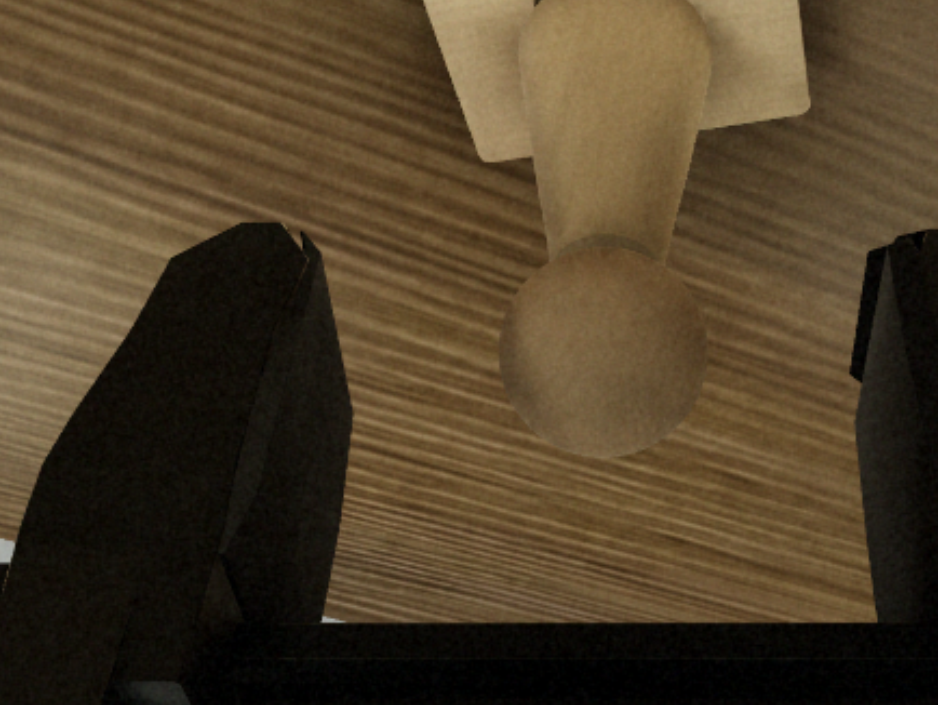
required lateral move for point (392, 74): Left.
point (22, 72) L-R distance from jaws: 8.1 cm left.
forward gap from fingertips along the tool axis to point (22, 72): 5.7 cm.
